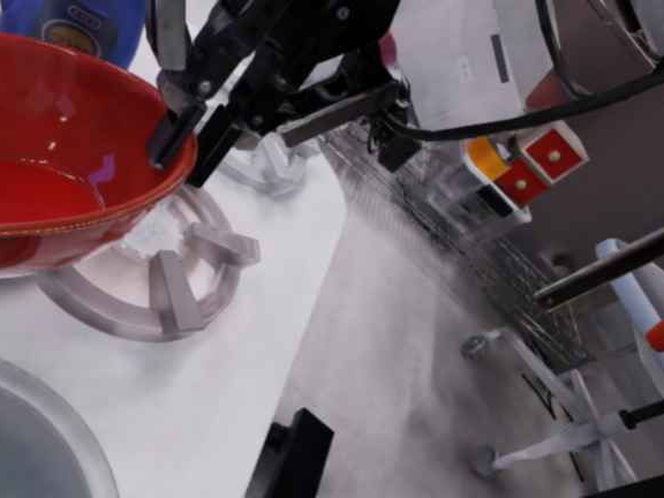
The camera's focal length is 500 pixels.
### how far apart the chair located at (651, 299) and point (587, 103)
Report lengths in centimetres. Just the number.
78.0

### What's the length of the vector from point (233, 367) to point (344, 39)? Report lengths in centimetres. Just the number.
18.3

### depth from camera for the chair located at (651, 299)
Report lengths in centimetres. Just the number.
84.1

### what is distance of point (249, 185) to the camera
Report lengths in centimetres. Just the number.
38.5

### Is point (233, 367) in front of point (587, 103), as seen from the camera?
Nope

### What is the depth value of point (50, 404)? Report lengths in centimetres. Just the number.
20.7

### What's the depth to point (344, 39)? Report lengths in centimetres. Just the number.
21.6

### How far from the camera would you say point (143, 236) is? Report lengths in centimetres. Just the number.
27.4

